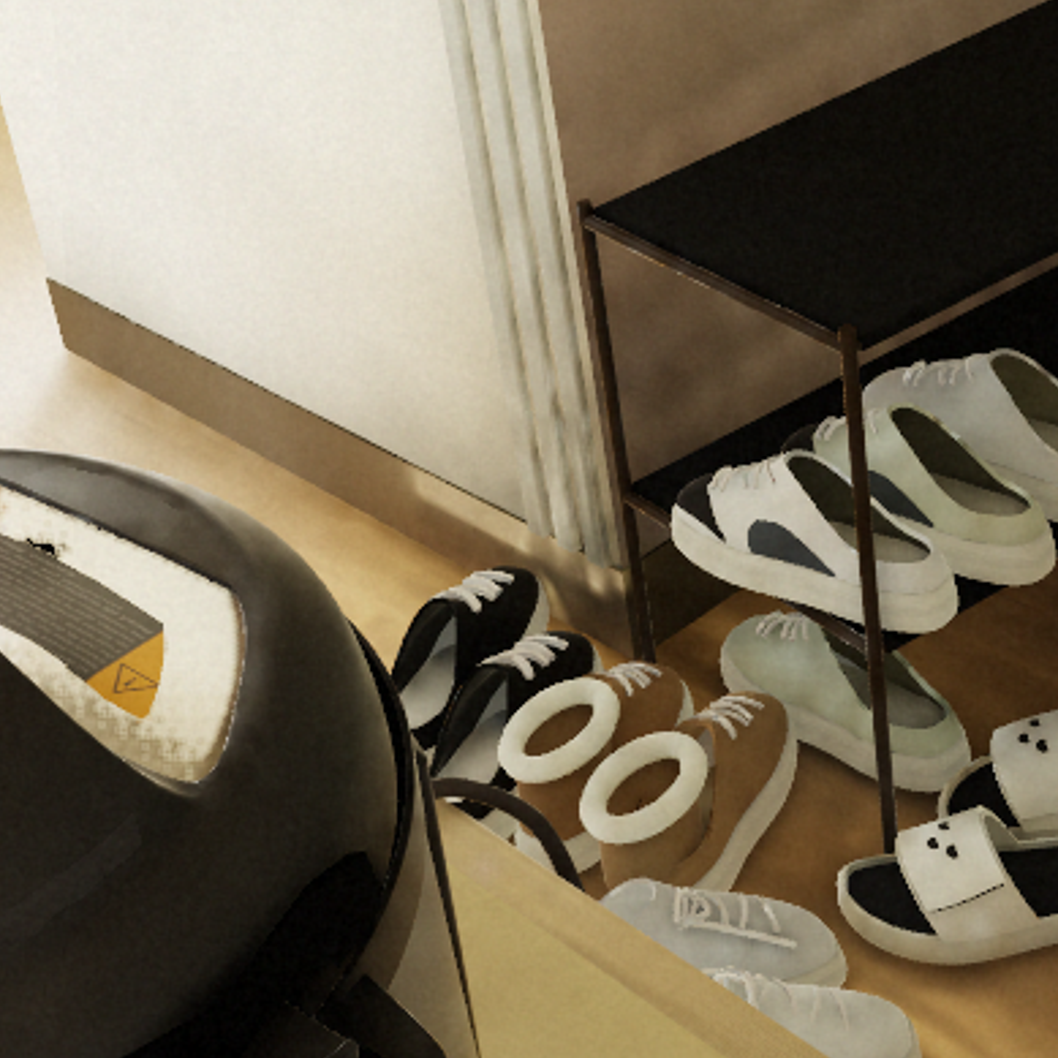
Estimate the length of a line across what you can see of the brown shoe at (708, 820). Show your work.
True size: about 13.2 cm
Edge pixels: (664, 731), (736, 876)
Size in the image = sqrt((736 - 664)^2 + (876 - 731)^2) = 162 px
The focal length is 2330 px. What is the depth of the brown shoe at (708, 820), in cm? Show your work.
Depth = focal length * true size / size in the image = 2330 * 13.2 / 162 = 189.9 cm
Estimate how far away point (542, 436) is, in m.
2.094
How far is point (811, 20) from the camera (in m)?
2.036
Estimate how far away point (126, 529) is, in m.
0.554
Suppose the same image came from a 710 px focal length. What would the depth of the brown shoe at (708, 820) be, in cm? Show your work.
Depth = focal length * true size / size in the image = 710 * 13.2 / 162 = 57.9 cm
